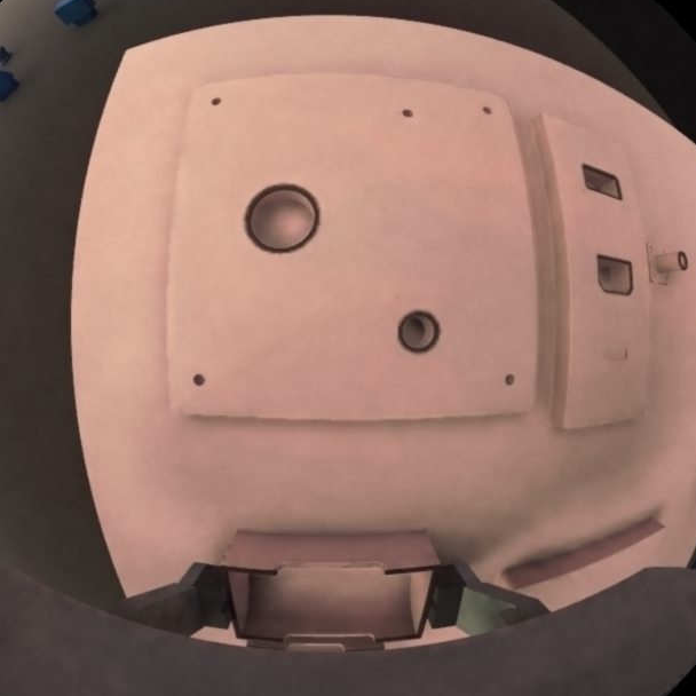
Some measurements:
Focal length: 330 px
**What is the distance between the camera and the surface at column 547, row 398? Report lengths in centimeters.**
10

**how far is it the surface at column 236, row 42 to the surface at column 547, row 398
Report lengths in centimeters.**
18

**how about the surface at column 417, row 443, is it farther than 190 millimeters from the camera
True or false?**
false

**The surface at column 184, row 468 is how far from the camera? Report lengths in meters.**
0.10

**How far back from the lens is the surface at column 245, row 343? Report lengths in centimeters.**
9

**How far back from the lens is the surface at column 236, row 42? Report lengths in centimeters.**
9

